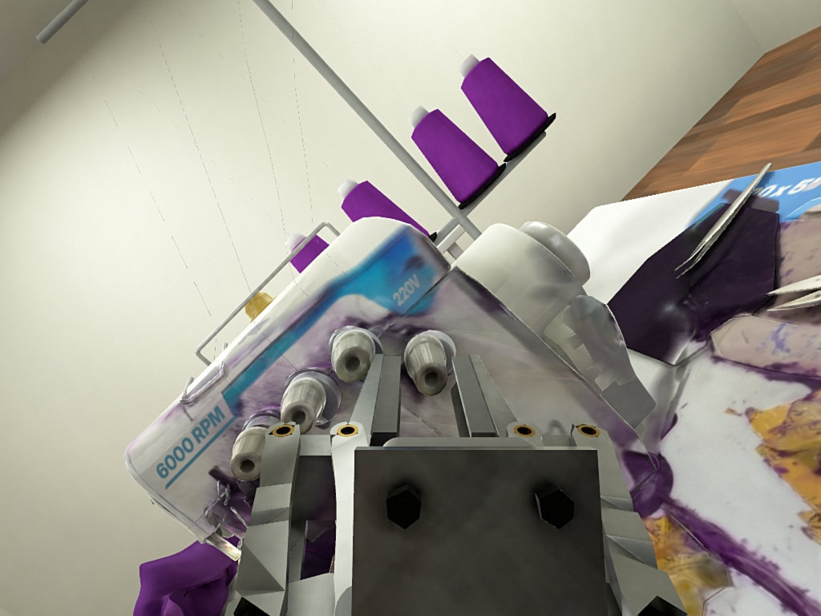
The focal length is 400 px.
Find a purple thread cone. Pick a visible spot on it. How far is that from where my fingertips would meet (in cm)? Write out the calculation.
Where the fingertips would meet: at (426, 376), depth ~ 18.6 cm
Purple thread cone: at (432, 129), depth ~ 49.7 cm
Ahead = object depth - fingertip depth = 49.7 - 18.6 = 31.1 cm
Right of the fingertips ~ 2.0 cm
Down from the fingertips ~ -25.1 cm
Straight-line distance = sqrt(ahead**2 + right**2 + down**2) = sqrt(31.1**2 + 2.0**2 + (-25.1)**2) = 40.0 cm
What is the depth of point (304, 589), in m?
0.07
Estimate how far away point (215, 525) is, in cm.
23.2
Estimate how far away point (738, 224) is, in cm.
34.4
